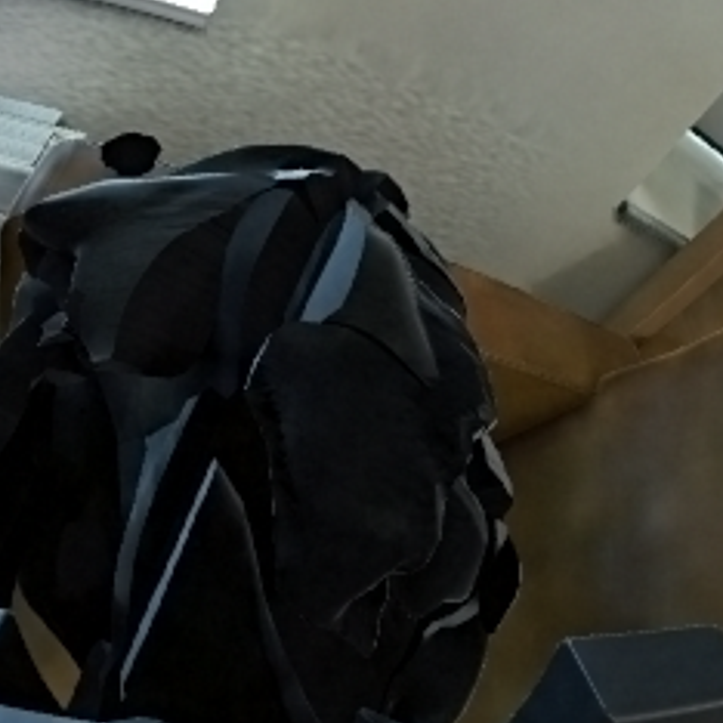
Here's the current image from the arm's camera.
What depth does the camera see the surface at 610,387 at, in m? 0.599 m
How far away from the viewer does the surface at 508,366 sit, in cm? 57.0 cm
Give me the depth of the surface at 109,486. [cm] 28.0 cm
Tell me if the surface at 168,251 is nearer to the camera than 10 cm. no
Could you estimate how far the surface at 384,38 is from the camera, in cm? 58.2 cm
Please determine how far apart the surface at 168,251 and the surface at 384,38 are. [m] 0.500 m
